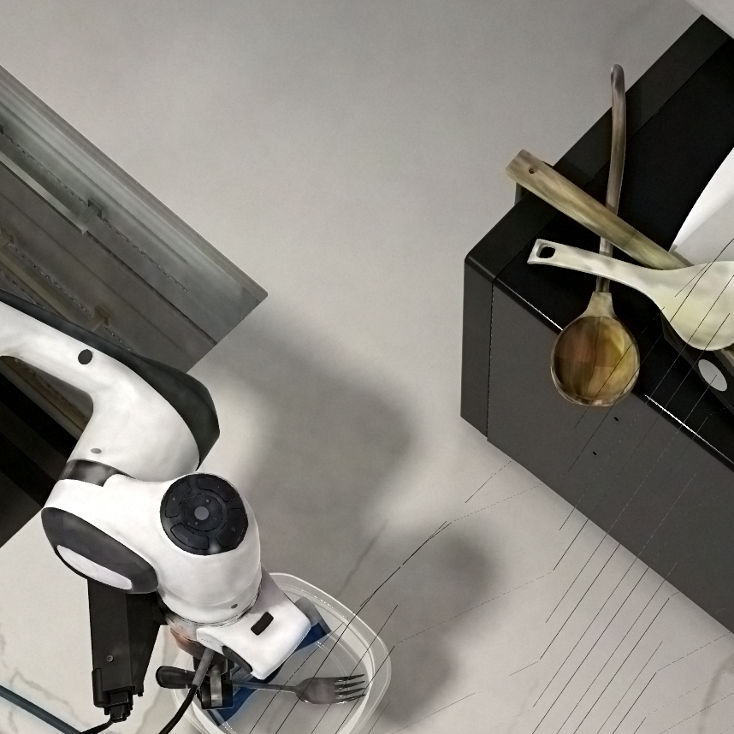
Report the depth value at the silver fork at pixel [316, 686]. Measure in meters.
3.88 m.

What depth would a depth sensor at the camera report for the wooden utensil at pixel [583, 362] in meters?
3.66 m.

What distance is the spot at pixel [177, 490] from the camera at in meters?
3.52 m.

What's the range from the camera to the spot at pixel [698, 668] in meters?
3.91 m.

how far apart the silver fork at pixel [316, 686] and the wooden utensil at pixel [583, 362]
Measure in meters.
0.43 m.

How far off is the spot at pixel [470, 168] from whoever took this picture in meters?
4.12 m.

